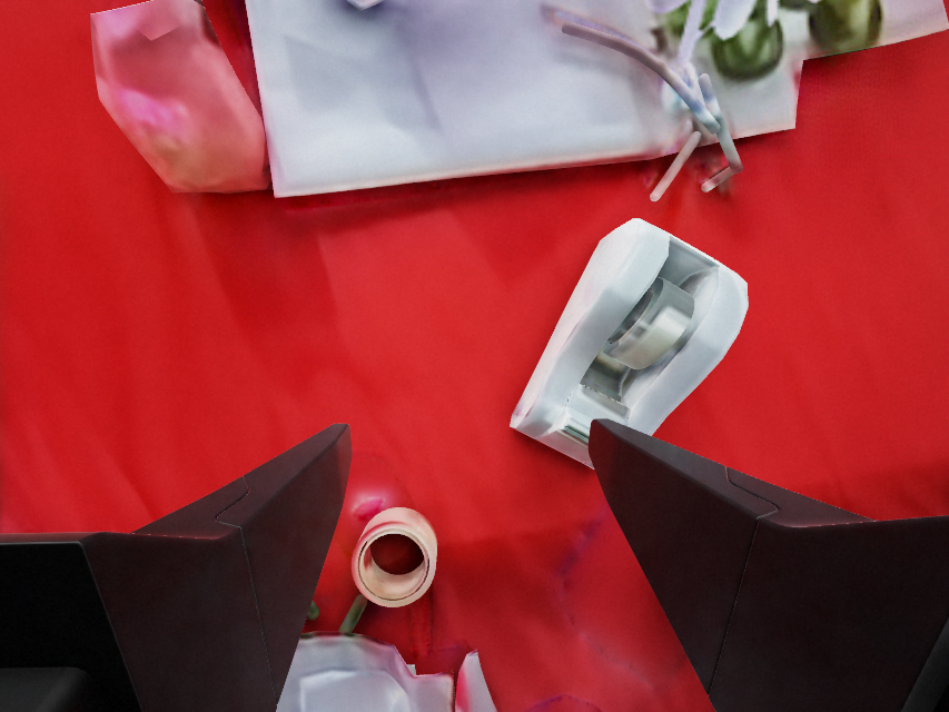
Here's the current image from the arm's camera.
Where is the beige masking tape roll located at (364, 576) vertically relative to where my hand is pointing, in the wrist camera image, in centimeters? No need to be exact.
9 down

What's the distance between the gripper's fingertips and the white tape dispenser located at (650, 347), in centimeters? No need to be exact. Digits only.
9

what correction lines the end effector up with the spot at (100, 20)? horizontal and vertical
Report lengths in centimeters. No need to be exact.
12 to the left / 12 up

